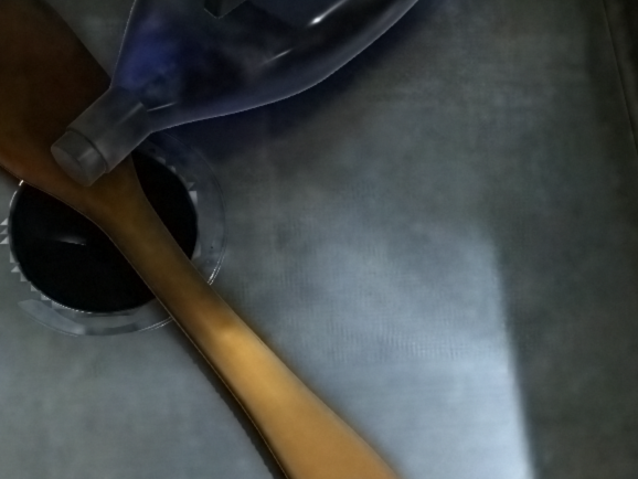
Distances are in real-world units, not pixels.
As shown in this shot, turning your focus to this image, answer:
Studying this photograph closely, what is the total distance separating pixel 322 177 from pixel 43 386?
16.8 cm

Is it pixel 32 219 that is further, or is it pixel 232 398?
pixel 32 219

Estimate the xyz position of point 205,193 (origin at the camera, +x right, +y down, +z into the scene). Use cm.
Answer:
(-5.4, -2.2, 62.9)

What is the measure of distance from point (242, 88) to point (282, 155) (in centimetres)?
4.7

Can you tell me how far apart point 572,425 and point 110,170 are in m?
0.24

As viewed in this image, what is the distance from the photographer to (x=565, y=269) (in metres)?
0.62

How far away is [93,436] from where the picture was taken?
0.57 metres

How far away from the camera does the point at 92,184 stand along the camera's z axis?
2.012 ft

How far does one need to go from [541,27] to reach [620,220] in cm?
11.5

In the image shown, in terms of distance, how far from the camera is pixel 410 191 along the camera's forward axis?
2.092ft

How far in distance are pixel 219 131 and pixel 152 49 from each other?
0.194 feet

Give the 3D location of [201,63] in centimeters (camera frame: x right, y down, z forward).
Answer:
(-5.4, -8.1, 60.3)

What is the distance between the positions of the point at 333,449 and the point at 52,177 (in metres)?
0.18

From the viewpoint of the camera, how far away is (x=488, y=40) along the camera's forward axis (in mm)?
679

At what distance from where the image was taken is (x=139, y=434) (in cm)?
57.1

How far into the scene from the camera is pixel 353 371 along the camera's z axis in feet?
1.95

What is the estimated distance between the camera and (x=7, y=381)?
0.58 metres

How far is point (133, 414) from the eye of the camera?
57.5 centimetres

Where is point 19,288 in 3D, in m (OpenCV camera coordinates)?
(-0.138, 0.022, 0.597)
